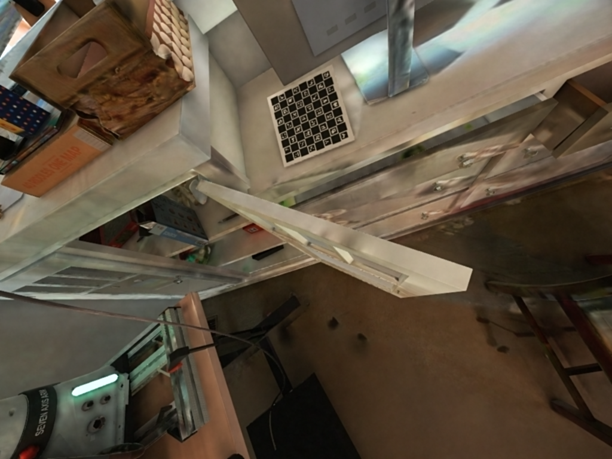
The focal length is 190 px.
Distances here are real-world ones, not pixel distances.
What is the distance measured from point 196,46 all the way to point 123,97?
0.276m

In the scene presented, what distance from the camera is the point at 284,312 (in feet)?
3.768

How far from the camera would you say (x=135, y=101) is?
0.325m

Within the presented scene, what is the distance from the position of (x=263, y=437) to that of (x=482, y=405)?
3.208ft

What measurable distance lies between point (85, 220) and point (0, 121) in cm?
20.8

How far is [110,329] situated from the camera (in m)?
1.018

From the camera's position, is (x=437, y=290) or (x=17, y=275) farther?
(x=17, y=275)

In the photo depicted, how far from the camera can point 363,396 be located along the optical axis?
3.210 ft

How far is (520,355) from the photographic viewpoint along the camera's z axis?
838 millimetres

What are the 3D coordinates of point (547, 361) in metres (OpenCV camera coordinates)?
(1.010, 0.555, 0.806)

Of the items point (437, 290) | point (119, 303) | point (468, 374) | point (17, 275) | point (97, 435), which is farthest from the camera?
point (119, 303)

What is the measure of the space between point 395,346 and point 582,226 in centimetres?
104.3

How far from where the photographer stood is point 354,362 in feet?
3.406

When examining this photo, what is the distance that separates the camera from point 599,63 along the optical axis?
1.341 ft

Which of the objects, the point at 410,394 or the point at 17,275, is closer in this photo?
the point at 17,275

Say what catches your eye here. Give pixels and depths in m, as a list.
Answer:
- open cabinet door [395, 266]: 0.247 m
- closed cabinet door [120, 277]: 0.811 m
- calibration board [311, 107]: 0.462 m
- brown container [93, 74]: 0.285 m

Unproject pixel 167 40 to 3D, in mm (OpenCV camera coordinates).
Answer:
(-229, -311, 318)

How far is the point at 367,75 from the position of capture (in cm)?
47.4
